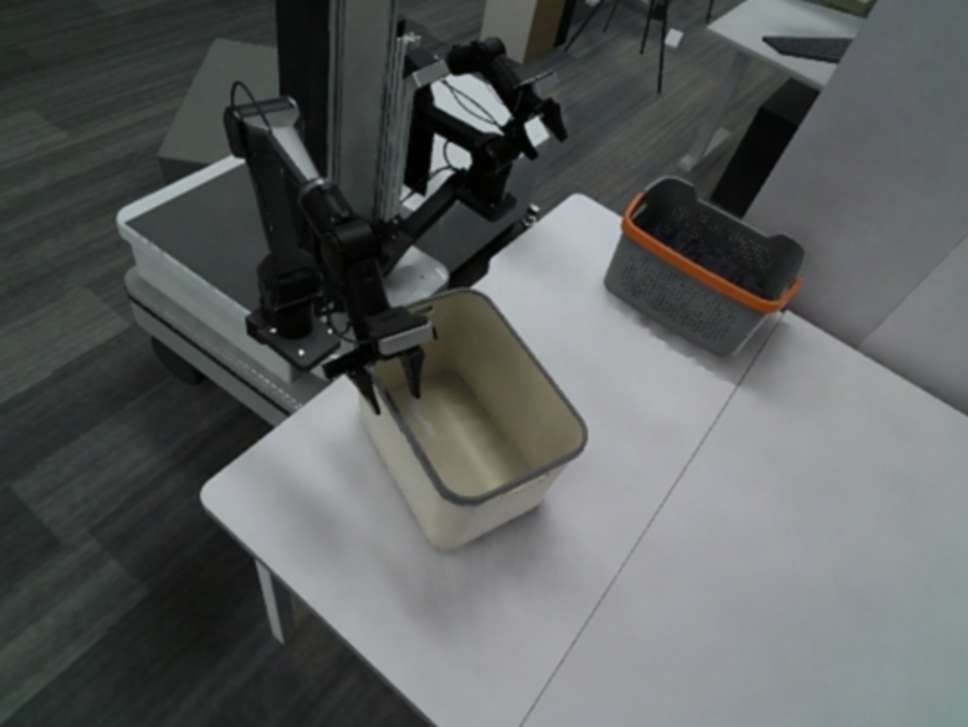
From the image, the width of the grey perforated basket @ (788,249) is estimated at 35 centimeters.
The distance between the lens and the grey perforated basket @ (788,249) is 140 centimeters.
